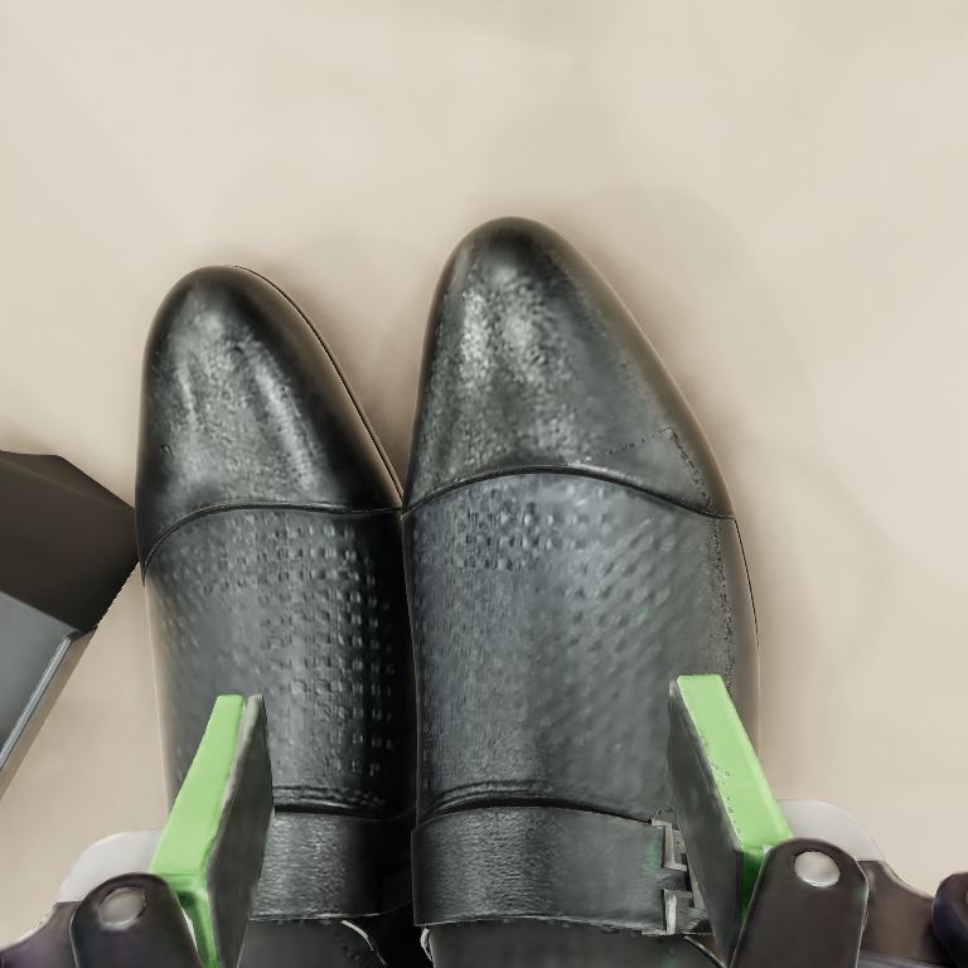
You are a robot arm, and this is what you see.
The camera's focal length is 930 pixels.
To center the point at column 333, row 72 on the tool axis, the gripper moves 1.3 inches left and 4.0 inches up.
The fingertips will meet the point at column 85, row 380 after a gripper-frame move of 4.6 inches left, 0.5 inches up and 6.2 inches forward.
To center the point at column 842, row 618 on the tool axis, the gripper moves 4.2 inches right and 1.6 inches down.
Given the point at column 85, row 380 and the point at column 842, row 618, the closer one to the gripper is the point at column 842, row 618.
